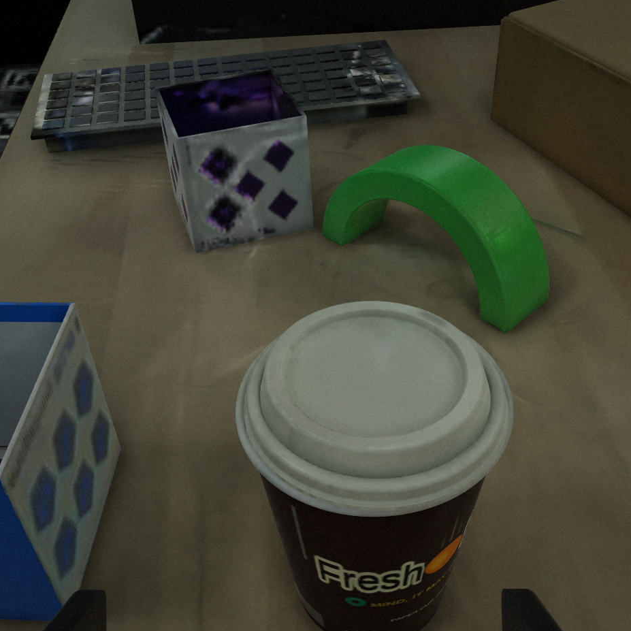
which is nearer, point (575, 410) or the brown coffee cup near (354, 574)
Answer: Looks like the brown coffee cup near (354, 574).
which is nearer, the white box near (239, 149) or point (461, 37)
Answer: Looks like the white box near (239, 149).
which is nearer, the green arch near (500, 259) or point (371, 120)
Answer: Looks like the green arch near (500, 259).
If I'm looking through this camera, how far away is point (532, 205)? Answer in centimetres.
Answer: 53.0 cm, roughly.
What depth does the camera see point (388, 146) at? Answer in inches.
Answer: 23.7 in or so.
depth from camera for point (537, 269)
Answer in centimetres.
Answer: 43.6 cm.
